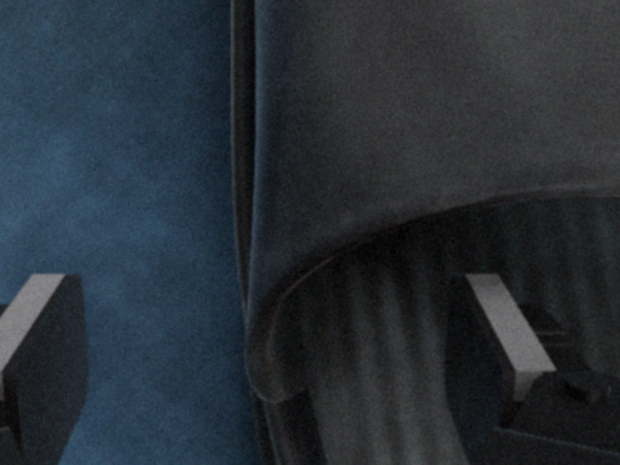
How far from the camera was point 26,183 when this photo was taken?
19.6cm

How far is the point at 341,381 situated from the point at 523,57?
0.246 ft

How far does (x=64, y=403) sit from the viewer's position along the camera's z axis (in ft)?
0.465

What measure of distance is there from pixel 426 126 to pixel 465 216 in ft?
0.189

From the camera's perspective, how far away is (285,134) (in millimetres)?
146

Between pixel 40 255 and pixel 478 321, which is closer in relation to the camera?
pixel 478 321

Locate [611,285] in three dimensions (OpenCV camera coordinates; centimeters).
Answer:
(5.9, 1.0, 19.2)

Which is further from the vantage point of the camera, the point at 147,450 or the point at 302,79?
the point at 147,450

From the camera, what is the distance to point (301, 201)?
14.3cm

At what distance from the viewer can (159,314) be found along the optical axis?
197 mm

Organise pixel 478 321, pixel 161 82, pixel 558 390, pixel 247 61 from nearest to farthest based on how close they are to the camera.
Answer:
pixel 558 390 < pixel 478 321 < pixel 247 61 < pixel 161 82

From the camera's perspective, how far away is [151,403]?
197 mm

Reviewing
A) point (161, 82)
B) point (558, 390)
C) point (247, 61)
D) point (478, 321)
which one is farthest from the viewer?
point (161, 82)

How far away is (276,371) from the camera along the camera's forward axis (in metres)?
0.165

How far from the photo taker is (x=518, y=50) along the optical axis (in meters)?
0.138

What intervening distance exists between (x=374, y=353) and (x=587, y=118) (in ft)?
0.227

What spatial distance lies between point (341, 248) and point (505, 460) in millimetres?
56

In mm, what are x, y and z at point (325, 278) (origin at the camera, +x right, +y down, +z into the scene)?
(3, 9, 187)

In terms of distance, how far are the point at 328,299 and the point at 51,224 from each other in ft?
0.190

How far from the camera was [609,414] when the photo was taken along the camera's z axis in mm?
106

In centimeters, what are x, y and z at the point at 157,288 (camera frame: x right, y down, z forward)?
(-3.1, 1.1, 19.7)

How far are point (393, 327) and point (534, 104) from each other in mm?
65

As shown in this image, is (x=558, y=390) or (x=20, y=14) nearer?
(x=558, y=390)
